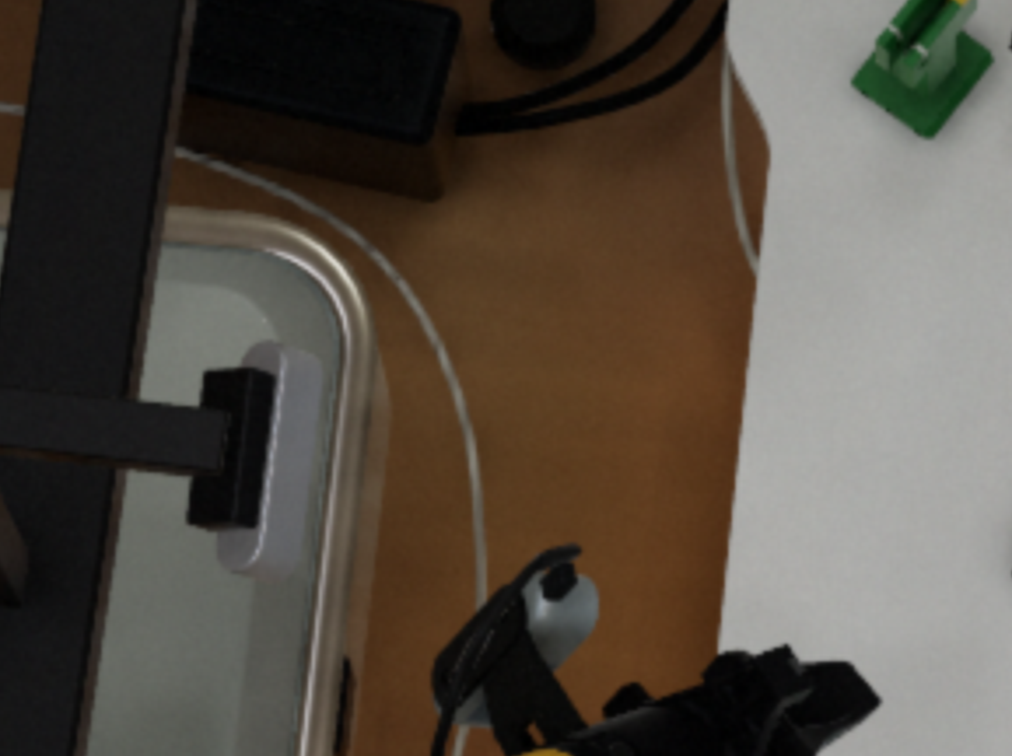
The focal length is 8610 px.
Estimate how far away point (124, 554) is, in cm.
403.3
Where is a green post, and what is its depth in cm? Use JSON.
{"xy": [936, 61], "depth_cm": 370.0}
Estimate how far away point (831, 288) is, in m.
3.73
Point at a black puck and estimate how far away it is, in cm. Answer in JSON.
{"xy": [551, 33], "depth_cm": 449.4}
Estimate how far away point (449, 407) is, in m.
4.47
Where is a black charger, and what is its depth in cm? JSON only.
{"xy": [362, 54], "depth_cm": 438.1}
